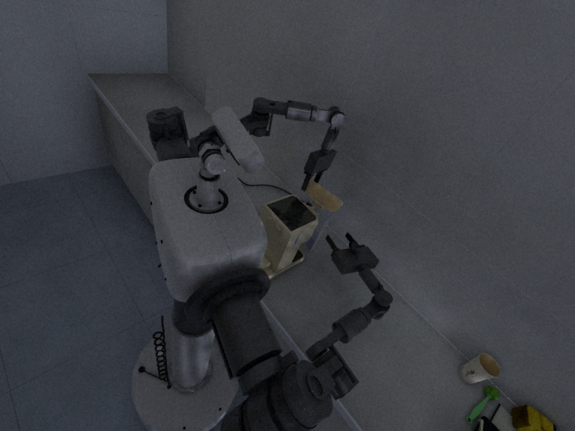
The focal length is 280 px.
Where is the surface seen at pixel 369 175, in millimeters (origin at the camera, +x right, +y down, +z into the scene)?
(371, -182, 1257)

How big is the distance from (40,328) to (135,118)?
133.1 centimetres

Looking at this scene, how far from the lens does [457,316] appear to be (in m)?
1.165

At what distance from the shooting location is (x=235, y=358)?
464mm

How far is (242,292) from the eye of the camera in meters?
0.514

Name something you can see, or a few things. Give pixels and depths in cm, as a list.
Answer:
- light grey board (503, 423): 103.4 cm
- green long handled brush (492, 393): 107.2 cm
- white printed paper cup (486, 367): 110.2 cm
- yellow sponge (526, 416): 100.7 cm

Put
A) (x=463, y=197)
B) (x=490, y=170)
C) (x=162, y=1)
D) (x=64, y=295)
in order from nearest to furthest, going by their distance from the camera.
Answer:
1. (x=490, y=170)
2. (x=463, y=197)
3. (x=64, y=295)
4. (x=162, y=1)

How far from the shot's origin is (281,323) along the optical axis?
3.540 feet

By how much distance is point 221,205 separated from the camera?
0.589 m

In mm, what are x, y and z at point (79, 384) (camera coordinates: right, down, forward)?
(-1066, 870, 1422)

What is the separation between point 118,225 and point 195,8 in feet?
5.323

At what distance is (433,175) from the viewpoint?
1.056 m

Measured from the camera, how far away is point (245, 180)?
1633 millimetres

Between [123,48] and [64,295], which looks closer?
[64,295]

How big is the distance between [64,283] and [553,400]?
98.09 inches

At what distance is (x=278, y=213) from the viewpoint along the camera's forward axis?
1.094 m

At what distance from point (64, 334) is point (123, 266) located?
0.494 m

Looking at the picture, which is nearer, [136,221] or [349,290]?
[349,290]
